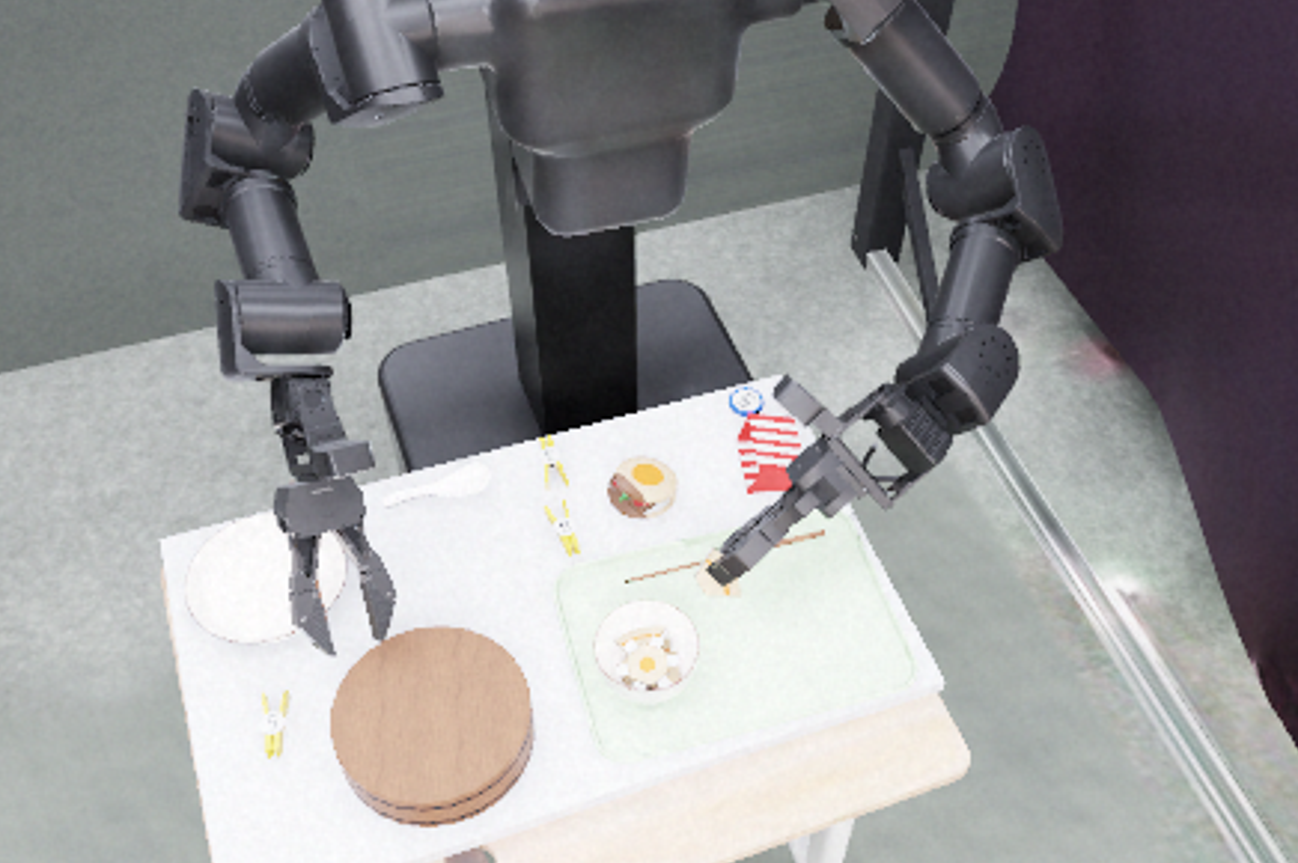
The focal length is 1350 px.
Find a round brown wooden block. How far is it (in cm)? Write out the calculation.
Pixel: (454, 718)
Endpoints: (331, 726), (535, 726)
Size in the image = 535 - 331 = 204 px
Physical size ≈ 21.1 cm
Distance from the camera = focal length × physical size / size in the image = 1350 × 21.1 / 204 = 139.6 cm
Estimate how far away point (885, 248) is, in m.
2.803
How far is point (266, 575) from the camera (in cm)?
157.1
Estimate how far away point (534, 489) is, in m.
1.668
